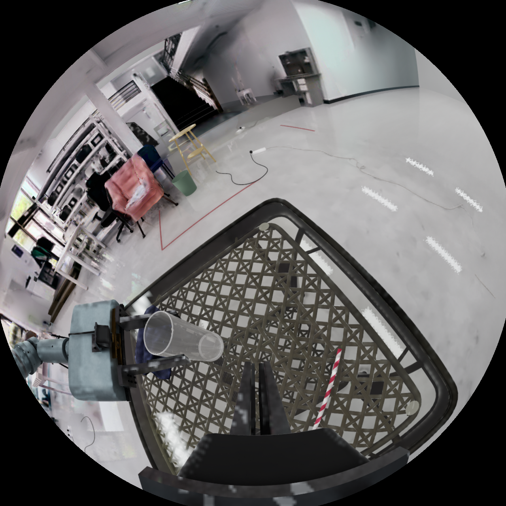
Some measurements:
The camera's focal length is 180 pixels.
Is the clear drinking glass at pixel <157, 338> positioned less than 28 cm from the arm's fingertips? Yes or no? -> yes
How far to the side of the end effector does pixel <231, 223> lie, in cm? -> left: 5.9 cm
Which would be closer to the fingertips, pixel <97, 372> or pixel <82, 327>? -> pixel <97, 372>
Is the gripper going to be short of pixel <231, 223> even after moving 25 cm in the direction it points? Yes or no? -> yes
